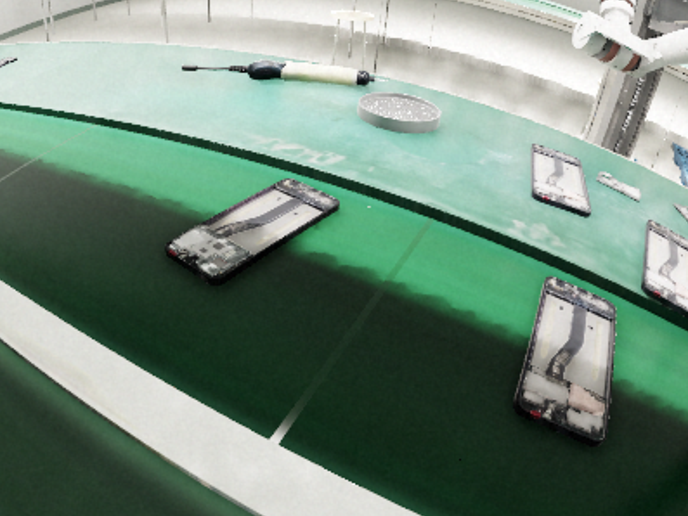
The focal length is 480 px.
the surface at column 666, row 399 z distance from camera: 33.3 cm.
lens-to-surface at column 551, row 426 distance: 30.0 cm.
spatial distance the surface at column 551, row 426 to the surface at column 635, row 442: 7.6 cm.
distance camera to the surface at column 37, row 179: 52.2 cm.
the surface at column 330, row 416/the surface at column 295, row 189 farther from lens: The surface at column 295, row 189.
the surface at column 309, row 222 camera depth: 45.4 cm.
